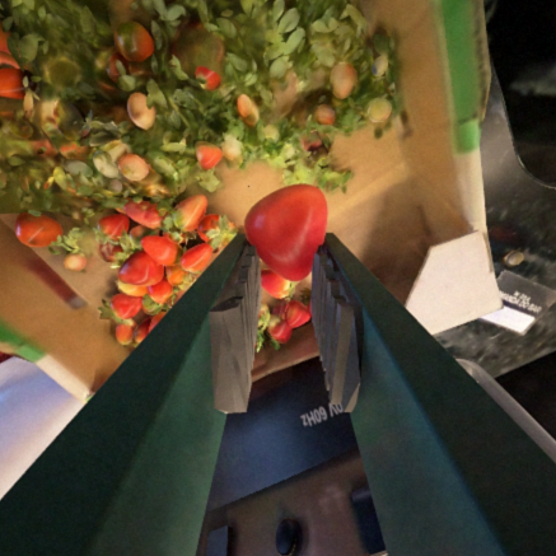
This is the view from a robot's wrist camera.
Measured from the camera, the red strawberry at (289, 224) is 5.7 cm away.
Taking point (173, 45) as the reference, point (285, 305) is farther away by 9.8 cm.
A straight line from the red strawberry at (289, 224) to point (269, 190) would be 14.2 cm long.
distance from point (174, 265) to point (173, 45) is roughly 15.1 cm
Depth-wise, point (174, 265) exceeds point (410, 15) by 9.8 cm.
